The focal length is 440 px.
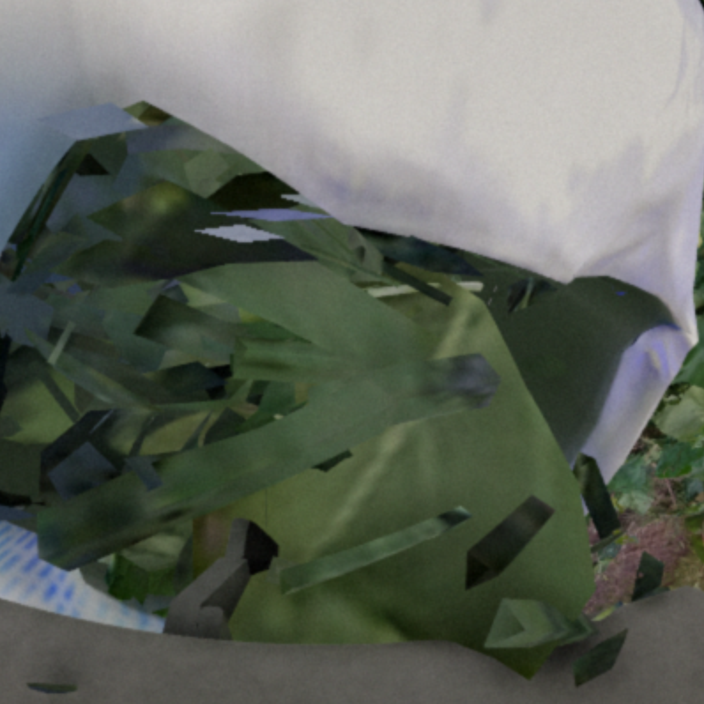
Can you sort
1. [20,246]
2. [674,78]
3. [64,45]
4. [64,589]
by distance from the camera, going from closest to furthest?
[64,45]
[20,246]
[674,78]
[64,589]

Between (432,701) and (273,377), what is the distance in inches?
2.82

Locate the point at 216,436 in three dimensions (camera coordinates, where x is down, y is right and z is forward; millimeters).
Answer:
(20, -33, 102)

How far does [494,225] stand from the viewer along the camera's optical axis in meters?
0.078

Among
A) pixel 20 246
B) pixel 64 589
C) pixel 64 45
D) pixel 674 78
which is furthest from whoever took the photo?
pixel 64 589

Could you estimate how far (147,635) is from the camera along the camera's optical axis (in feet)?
0.242

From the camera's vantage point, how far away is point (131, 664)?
6.6 cm

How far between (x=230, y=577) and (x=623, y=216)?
0.164 metres

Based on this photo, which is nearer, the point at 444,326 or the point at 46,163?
the point at 46,163

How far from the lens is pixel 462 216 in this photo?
0.071 meters

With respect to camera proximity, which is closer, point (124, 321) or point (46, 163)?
point (46, 163)

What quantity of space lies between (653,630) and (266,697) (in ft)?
0.287

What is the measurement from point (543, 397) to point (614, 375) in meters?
0.046

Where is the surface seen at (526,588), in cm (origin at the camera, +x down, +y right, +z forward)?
(4.8, 3.6, 7.7)

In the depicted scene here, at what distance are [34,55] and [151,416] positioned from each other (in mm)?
79

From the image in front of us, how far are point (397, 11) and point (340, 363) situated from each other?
65 millimetres

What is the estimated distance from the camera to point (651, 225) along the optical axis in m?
0.148

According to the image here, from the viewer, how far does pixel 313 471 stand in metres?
0.119

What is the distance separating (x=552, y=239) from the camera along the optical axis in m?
0.097

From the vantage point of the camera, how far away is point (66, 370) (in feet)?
0.263

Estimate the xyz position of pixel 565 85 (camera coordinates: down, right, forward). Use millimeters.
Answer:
(-52, 42, 69)

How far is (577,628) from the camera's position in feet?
0.219
